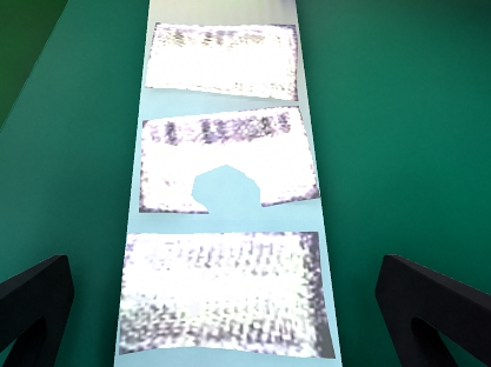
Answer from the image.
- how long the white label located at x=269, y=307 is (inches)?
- 2.3 in or so.
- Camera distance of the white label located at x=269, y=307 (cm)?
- 9.0 cm, roughly.
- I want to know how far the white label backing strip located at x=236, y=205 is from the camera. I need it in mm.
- Roughly 103 mm.
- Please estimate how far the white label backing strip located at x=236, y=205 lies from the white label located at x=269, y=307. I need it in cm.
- They're about 3.1 cm apart.
